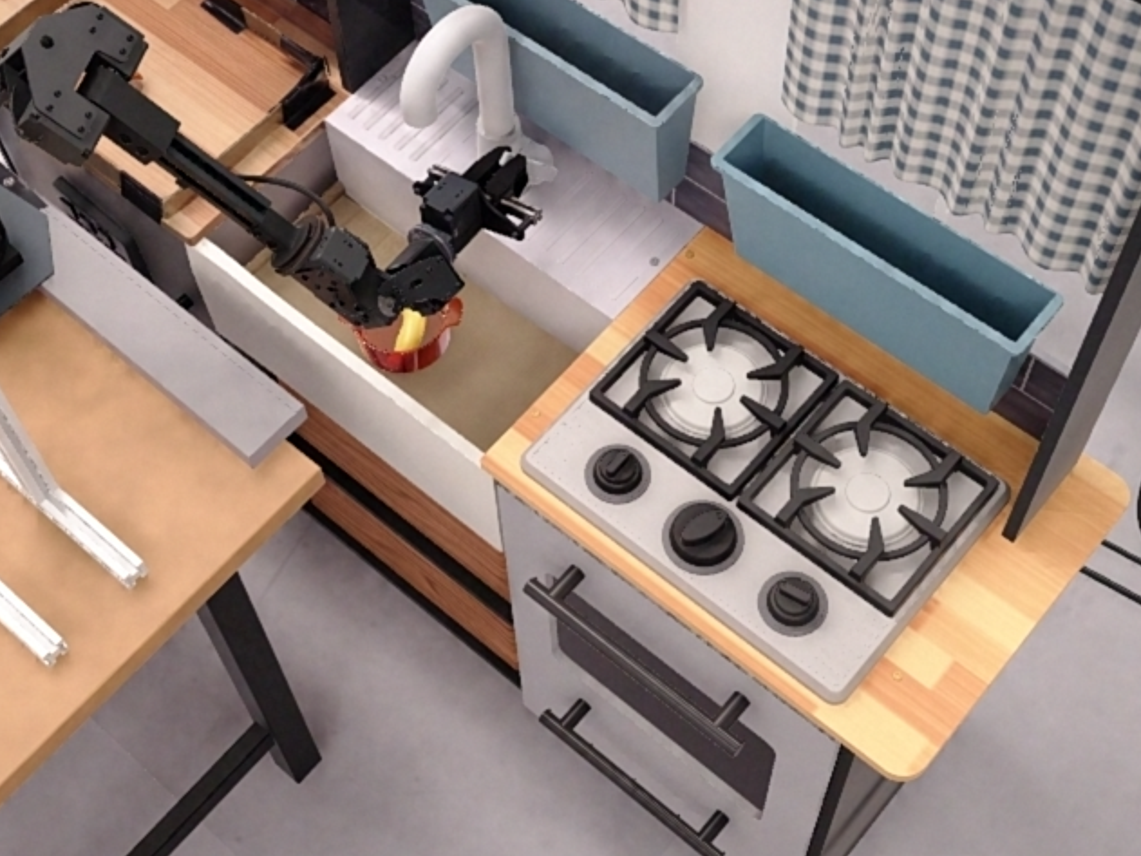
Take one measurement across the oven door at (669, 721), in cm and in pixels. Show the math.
True span ≈ 31.4 cm
Edge pixels: (511, 601), (813, 831)
Span in the image = √((813 - 511)² + (831 - 601)²) = 380 px
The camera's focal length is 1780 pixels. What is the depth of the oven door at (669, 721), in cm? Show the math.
Distance = focal length × true span / span in the image = 1780 × 31.4 / 380 = 147.1 cm
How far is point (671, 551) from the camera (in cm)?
127.6
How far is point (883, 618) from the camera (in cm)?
124.0
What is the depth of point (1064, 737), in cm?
173.2
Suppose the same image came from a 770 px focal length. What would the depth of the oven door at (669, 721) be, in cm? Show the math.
Distance = focal length × true span / span in the image = 770 × 31.4 / 380 = 63.6 cm
